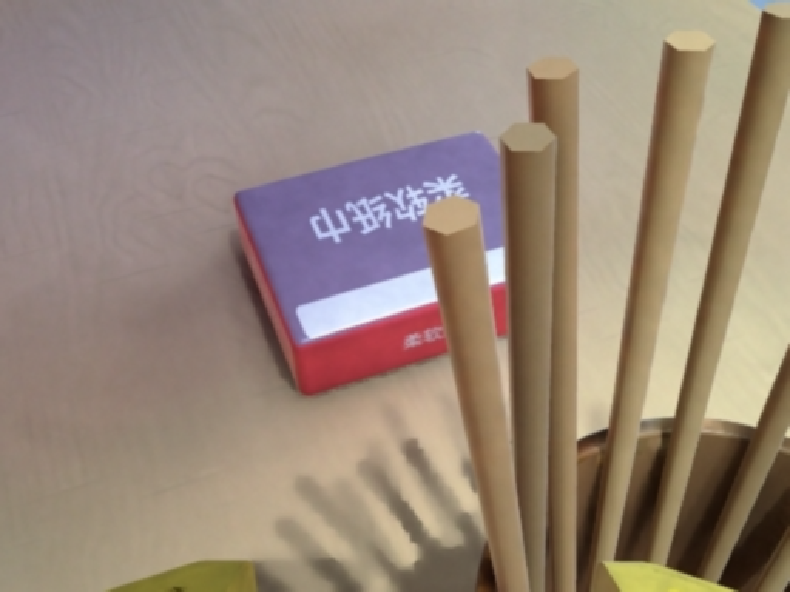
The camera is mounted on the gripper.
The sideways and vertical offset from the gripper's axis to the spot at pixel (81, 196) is 17.8 centimeters to the left and 10.4 centimeters down.
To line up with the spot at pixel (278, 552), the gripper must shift left.
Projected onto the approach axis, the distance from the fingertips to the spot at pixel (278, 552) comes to 18.8 centimeters.
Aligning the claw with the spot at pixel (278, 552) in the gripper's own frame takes 5.2 centimeters to the left and 16.8 centimeters down.
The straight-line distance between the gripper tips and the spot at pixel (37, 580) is 28.3 centimeters.
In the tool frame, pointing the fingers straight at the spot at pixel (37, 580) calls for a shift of 13.7 centimeters to the left and 17.4 centimeters down.
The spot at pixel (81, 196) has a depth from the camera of 48.2 centimeters.
